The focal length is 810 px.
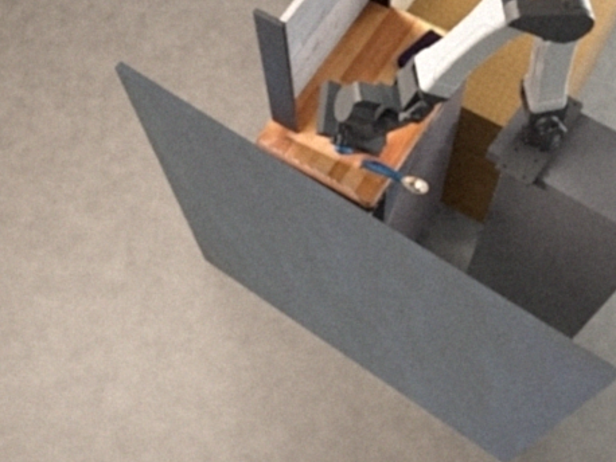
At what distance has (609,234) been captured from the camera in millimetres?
1463

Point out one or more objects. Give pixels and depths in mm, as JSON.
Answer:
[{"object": "spoon", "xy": [390, 172], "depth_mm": 1490}]

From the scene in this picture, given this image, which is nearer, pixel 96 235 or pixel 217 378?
pixel 217 378

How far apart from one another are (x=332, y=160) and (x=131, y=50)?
1.27 m

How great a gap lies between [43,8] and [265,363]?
1405mm

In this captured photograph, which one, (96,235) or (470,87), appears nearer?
(470,87)

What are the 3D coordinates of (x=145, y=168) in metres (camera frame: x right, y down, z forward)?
(-0.477, -0.184, 2.385)

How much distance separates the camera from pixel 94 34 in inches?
101.94

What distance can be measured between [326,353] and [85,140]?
3.217ft

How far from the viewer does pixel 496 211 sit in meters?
1.66

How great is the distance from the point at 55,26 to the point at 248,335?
122.7 centimetres

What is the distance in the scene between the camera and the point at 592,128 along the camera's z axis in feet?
4.76

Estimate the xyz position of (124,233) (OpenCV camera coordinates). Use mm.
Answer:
(-523, 6, 2305)

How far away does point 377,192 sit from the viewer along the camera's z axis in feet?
4.90

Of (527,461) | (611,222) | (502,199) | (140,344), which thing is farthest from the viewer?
(140,344)

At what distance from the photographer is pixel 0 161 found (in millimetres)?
2420

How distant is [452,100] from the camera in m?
1.70

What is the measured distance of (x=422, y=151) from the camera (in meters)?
1.69
